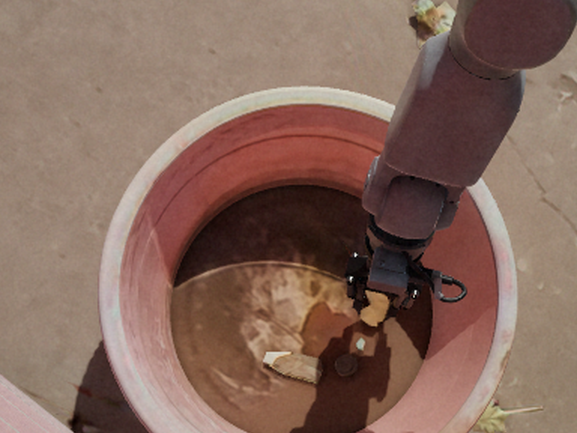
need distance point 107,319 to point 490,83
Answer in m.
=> I get 0.54 m.
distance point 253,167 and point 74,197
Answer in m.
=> It comes to 0.24 m.
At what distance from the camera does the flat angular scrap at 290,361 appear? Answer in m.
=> I'd say 1.51 m.
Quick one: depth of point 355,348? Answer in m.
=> Maybe 1.52 m.
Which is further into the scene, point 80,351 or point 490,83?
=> Point 80,351, it's more distant.
